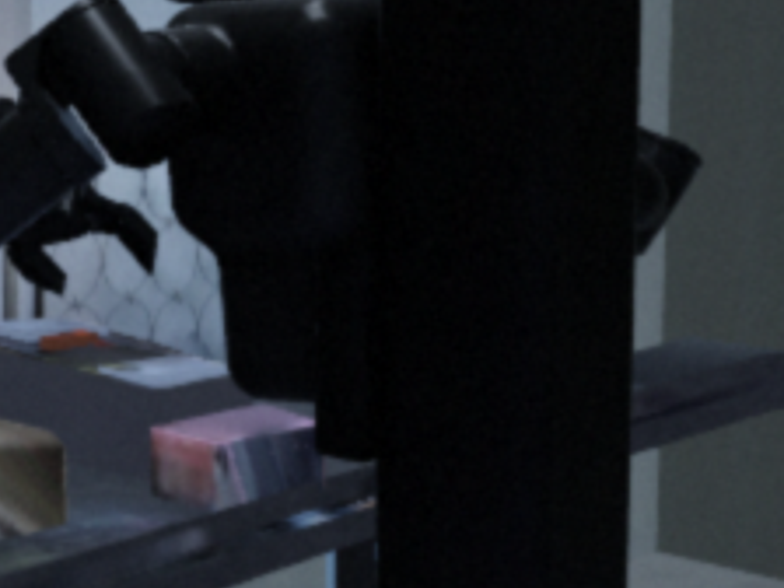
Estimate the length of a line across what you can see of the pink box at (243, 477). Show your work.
Actual span ≈ 18.4 cm
Edges: (150, 477), (324, 477)
Span in pixels = 324 − 150 = 174 px
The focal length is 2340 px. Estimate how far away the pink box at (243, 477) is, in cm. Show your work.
Depth = focal length × actual span ÷ span in pixels = 2340 × 18.4 ÷ 174 = 247.4 cm
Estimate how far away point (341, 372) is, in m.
2.04
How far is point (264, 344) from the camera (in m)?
2.10
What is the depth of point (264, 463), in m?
2.42
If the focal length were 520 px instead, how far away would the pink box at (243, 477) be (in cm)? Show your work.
Depth = focal length × actual span ÷ span in pixels = 520 × 18.4 ÷ 174 = 55.0 cm
